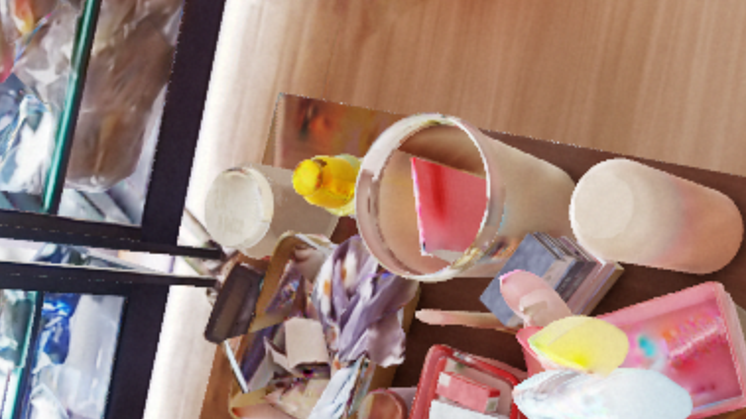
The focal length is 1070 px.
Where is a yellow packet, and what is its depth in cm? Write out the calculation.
Pixel: (603, 345)
Opposite edges: (533, 336), (625, 354)
Apparent size = √((625 − 533)² + (354 − 336)²) = 94 px
Physical size ≈ 8.0 cm
Distance = focal length × physical size / apparent size = 1070 × 8.0 / 94 = 91.1 cm
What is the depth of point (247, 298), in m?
1.451
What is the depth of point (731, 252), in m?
1.113
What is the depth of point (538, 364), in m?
1.087
